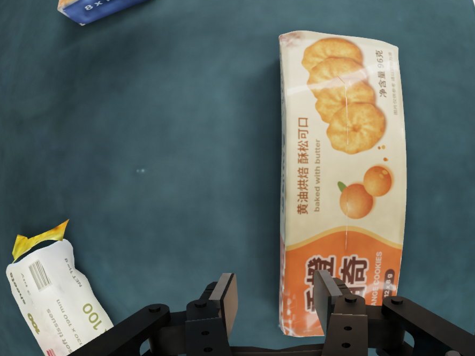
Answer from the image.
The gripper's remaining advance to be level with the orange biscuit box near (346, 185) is 4 cm.
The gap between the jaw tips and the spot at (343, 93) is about 14 cm.
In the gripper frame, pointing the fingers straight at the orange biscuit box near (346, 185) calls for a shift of 5 cm right and 6 cm up.
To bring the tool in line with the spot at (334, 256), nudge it right.
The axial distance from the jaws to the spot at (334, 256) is 4 cm.
